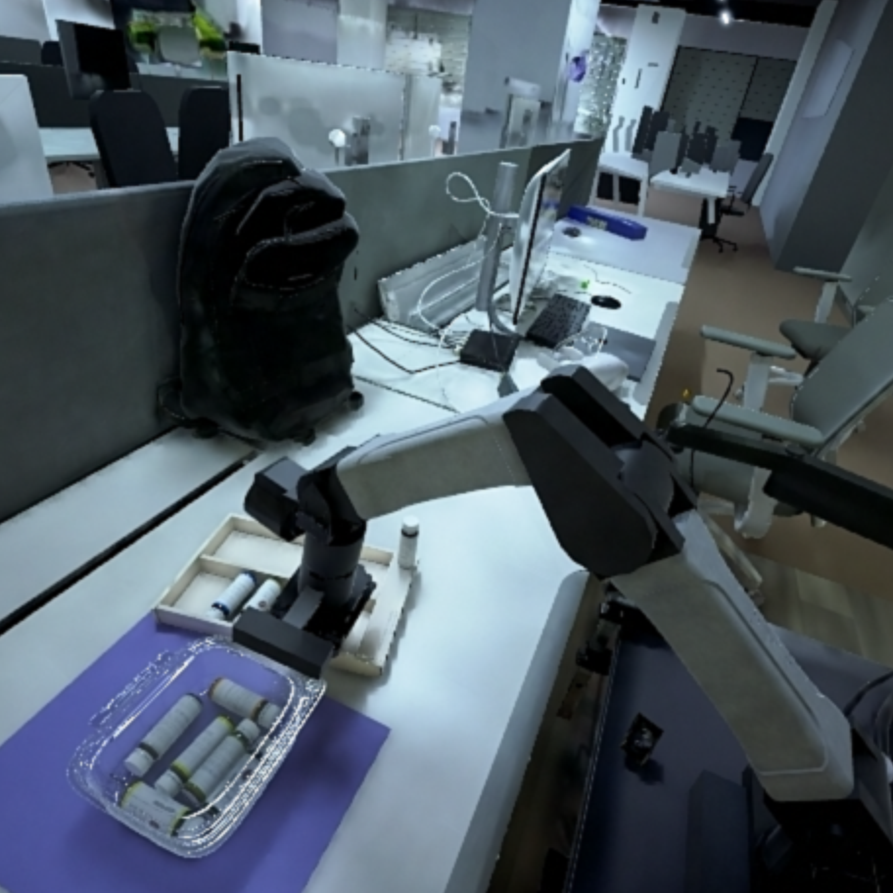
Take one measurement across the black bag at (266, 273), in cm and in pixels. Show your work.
True size ≈ 51.6 cm
Edges: (257, 438), (275, 137)
Apparent size = sqrt((275 - 257)^2 + (438 - 137)^2) = 302 px
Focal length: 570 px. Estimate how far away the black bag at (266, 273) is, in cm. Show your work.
Distance = focal length * true size / apparent size = 570 * 51.6 / 302 = 97.4 cm
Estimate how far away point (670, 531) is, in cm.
34.7
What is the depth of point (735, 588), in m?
0.377
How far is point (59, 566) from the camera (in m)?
0.732
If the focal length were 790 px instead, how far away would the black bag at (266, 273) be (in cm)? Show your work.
Distance = focal length * true size / apparent size = 790 * 51.6 / 302 = 135.0 cm
